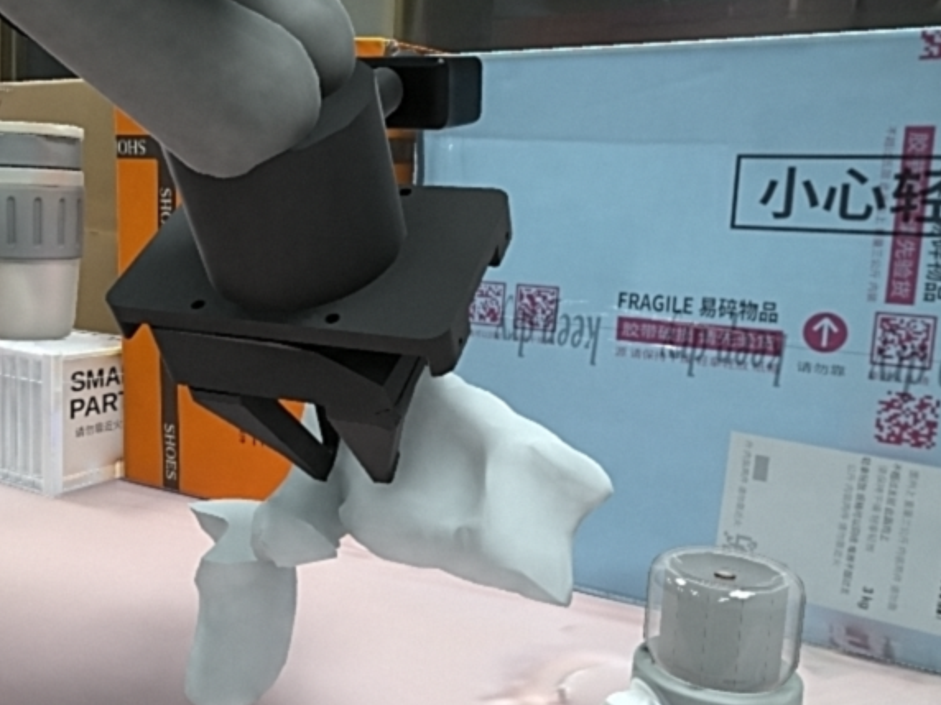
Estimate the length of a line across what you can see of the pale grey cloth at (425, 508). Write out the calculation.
Physical span ≈ 13.2 cm
Opposite edges: (194, 581), (588, 458)
Span in pixels = sqrt((588 - 194)^2 + (581 - 458)^2) = 413 px
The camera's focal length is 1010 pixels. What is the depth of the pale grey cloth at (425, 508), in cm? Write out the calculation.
Distance = focal length * physical span / span in pixels = 1010 * 13.2 / 413 = 32.3 cm
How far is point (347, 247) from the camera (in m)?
0.253
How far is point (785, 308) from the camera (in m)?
0.457
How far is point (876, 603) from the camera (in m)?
0.449
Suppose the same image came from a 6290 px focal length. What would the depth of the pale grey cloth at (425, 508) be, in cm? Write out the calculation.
Distance = focal length * physical span / span in pixels = 6290 * 13.2 / 413 = 201.0 cm
